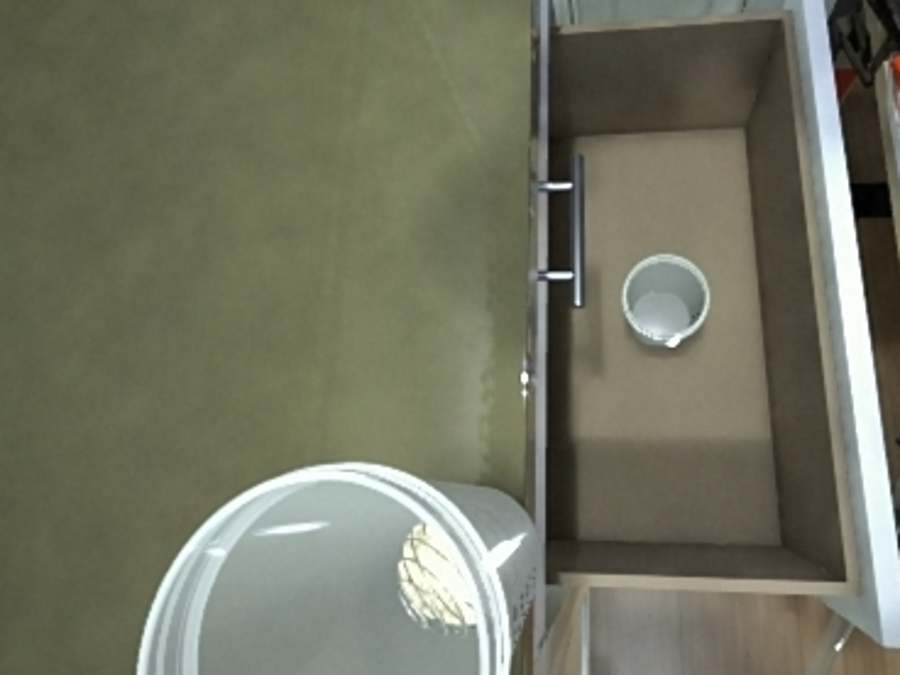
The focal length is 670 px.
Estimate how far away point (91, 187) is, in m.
0.437
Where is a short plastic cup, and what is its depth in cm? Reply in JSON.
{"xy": [668, 311], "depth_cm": 83.6}
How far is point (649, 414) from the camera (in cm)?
80.7
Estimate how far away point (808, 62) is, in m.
0.627
